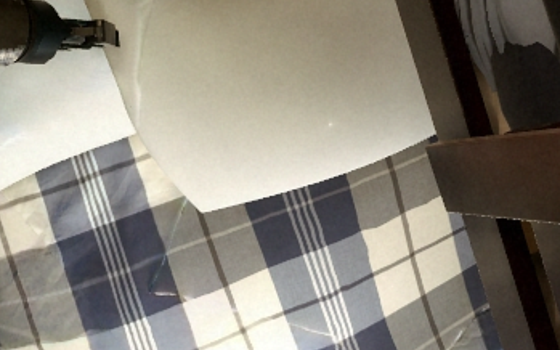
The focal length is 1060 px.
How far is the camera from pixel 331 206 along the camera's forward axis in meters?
1.75

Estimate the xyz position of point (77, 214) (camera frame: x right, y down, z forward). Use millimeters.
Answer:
(-321, 62, 1684)

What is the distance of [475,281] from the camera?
1.78 metres

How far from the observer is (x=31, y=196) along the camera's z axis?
167.6 cm

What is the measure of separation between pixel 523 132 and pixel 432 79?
0.683 feet

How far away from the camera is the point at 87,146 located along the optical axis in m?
1.66

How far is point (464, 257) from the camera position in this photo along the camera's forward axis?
70.05 inches

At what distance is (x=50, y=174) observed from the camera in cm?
168.0

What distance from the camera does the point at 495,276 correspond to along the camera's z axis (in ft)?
3.31

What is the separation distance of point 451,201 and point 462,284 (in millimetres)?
817

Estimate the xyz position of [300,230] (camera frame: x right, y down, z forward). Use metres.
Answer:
(0.035, 0.091, 1.741)

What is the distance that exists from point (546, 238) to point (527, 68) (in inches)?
5.49

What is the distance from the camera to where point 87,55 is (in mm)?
1552

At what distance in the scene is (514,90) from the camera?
0.90 m

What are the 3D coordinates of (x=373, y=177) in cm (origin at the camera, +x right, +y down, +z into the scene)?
(15.5, 0.4, 175.6)
